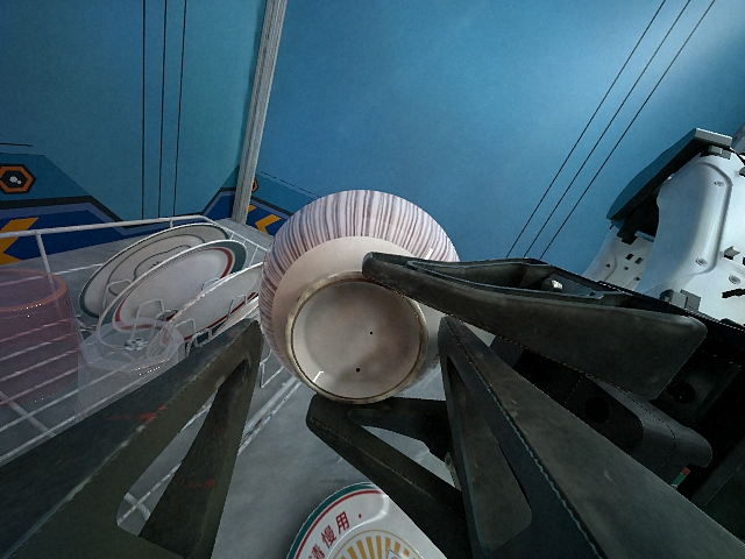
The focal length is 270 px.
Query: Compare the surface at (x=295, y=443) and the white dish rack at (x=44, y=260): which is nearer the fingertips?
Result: The surface at (x=295, y=443).
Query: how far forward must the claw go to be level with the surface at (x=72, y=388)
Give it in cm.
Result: 8.8 cm.
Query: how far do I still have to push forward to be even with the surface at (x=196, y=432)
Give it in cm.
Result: 6.3 cm.
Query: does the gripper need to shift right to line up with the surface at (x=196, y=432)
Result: No.
